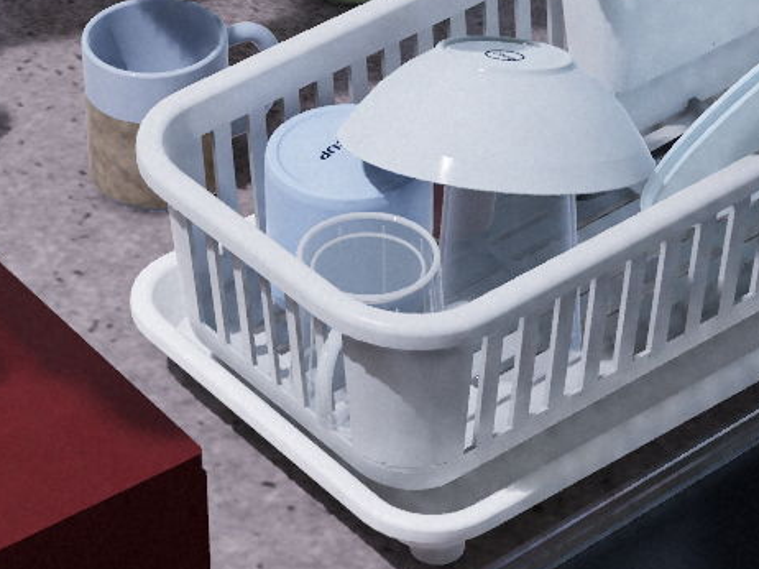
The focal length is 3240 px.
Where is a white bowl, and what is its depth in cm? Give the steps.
Location: (521, 132)
Edge pixels: (361, 100), (635, 128)
Apparent size = sqrt((635 - 361)^2 + (128 - 100)^2) = 275 px
Real size: about 12.8 cm
Depth = focal length * real size / apparent size = 3240 * 12.8 / 275 = 150.8 cm
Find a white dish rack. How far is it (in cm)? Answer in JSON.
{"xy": [641, 344], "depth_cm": 157.4}
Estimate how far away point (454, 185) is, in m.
1.482
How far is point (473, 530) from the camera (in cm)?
148.5
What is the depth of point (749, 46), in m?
1.739
